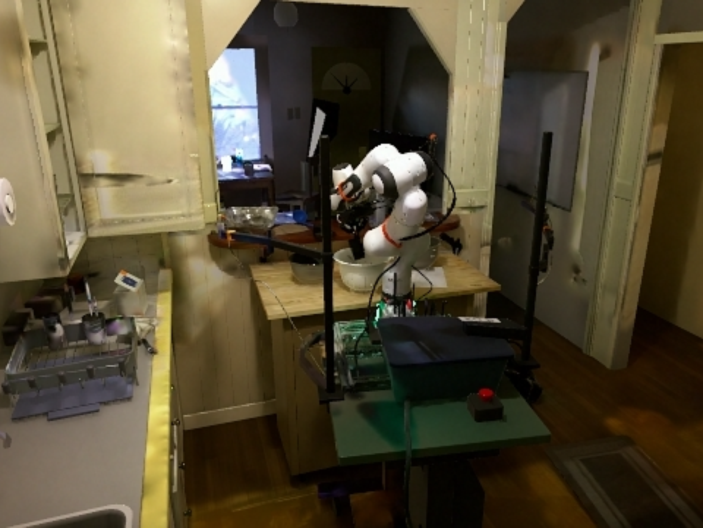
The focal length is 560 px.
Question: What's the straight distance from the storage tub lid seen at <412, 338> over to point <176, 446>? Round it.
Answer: 1.0 m

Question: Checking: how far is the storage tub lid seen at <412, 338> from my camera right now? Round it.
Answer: 1.8 m

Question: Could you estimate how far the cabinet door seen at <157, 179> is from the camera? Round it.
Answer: 2.2 m

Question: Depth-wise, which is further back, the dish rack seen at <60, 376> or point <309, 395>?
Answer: point <309, 395>

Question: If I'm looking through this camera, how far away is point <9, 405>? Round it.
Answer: 1.7 m

